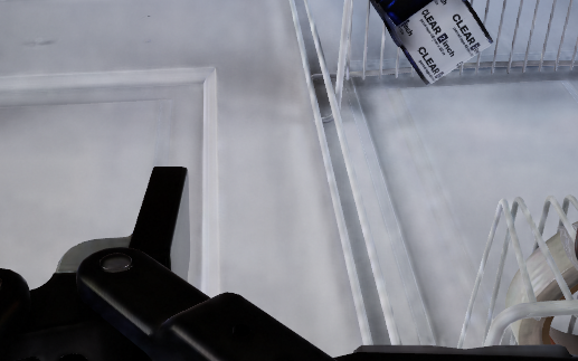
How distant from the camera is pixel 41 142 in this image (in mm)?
539

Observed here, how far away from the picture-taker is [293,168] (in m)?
0.506

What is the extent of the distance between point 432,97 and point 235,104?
0.504 ft

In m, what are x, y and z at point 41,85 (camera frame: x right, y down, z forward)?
(-0.201, -0.077, 0.610)

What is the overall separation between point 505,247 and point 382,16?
0.917 ft

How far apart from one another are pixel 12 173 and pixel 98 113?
89 millimetres

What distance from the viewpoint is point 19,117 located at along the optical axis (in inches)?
22.31

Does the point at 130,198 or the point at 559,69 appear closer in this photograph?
the point at 130,198

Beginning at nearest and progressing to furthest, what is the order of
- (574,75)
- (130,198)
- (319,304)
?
1. (319,304)
2. (130,198)
3. (574,75)

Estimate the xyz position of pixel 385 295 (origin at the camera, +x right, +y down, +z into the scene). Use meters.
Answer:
(0.048, 0.057, 0.371)

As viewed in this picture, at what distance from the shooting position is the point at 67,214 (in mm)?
473

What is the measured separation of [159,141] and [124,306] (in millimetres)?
446

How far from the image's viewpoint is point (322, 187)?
0.488m

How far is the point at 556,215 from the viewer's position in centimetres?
46.9

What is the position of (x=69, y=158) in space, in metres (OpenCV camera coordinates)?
(-0.153, -0.016, 0.523)

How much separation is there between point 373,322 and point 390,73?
0.265 metres

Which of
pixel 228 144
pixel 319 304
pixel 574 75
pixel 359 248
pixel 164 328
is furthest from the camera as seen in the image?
pixel 574 75

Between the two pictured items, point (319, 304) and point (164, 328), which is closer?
point (164, 328)

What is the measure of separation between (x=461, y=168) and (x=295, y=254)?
0.476ft

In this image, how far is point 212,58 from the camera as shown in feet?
2.085

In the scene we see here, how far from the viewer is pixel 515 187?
0.493 metres

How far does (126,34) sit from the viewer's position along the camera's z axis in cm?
67.5

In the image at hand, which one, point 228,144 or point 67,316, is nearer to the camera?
point 67,316
